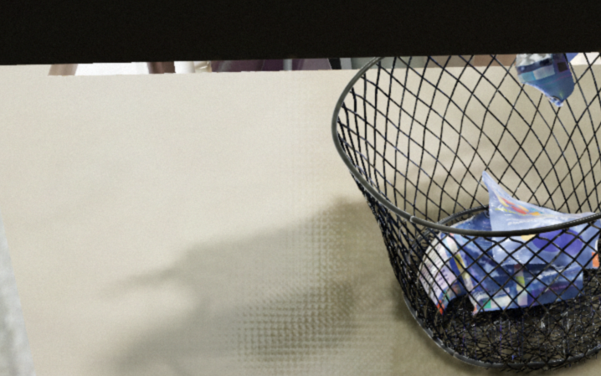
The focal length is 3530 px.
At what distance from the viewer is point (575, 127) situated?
6.364 feet

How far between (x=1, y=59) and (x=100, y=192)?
69.2cm

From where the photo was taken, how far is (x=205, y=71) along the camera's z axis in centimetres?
257.7

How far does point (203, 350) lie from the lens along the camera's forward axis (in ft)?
6.260

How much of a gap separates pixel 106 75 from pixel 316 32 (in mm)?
826

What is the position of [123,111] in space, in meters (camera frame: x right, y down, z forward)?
(-0.106, -0.045, 2.105)

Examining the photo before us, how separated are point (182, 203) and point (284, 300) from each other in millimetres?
116

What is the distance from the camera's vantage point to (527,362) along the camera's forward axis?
72.83 inches

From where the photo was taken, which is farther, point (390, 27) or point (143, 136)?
point (143, 136)

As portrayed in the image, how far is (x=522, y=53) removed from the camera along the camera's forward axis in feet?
4.317

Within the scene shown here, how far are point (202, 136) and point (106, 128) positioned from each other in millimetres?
60

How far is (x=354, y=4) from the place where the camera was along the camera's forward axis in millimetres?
1314

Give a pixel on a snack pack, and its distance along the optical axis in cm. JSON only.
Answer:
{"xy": [555, 80], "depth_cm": 181.5}

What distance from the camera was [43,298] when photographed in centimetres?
196.3

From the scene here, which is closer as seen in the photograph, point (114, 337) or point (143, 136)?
point (114, 337)

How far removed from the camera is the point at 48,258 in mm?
1993

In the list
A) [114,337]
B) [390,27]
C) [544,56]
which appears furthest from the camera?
[114,337]

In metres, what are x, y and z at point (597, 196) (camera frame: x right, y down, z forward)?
(0.163, 0.005, 1.943)

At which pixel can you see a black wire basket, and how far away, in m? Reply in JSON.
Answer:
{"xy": [358, 177], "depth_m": 1.837}
